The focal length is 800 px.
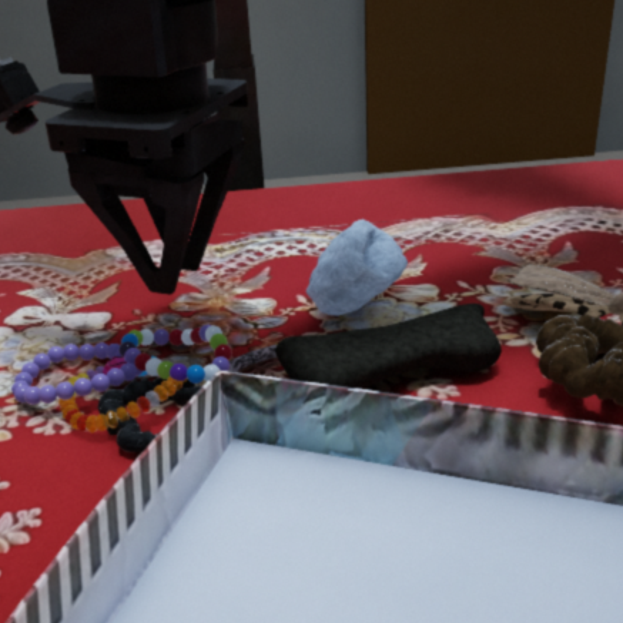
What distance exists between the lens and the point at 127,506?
1.019 feet

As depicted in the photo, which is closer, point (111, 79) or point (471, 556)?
point (471, 556)

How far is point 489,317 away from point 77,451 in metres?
0.254

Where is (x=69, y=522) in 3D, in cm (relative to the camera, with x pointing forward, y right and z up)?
(34.8, -10.7, -9.3)

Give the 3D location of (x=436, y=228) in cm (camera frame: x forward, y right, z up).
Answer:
(61.8, 9.6, 6.3)

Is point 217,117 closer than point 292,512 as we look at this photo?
No

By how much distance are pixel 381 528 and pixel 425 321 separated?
5.63 inches

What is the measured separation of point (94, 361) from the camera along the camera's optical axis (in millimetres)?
469

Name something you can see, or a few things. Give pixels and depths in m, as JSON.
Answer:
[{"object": "multicolour round bead bracelet", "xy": [184, 337], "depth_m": 0.471}, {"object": "dark elongated block", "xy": [381, 347], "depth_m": 0.424}, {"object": "pale blue lumpy block", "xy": [349, 287], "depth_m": 0.465}, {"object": "orange bead bracelet", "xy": [66, 408], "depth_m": 0.411}]

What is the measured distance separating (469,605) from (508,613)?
0.046 feet

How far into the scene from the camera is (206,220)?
449mm

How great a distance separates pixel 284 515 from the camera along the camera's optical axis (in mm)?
342

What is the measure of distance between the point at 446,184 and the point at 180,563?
46.9 centimetres

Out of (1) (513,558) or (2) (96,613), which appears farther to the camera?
(1) (513,558)

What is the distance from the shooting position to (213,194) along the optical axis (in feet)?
1.448

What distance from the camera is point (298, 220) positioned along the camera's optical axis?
64.8 centimetres

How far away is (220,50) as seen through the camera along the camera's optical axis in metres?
0.866

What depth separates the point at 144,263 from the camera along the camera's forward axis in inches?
16.95
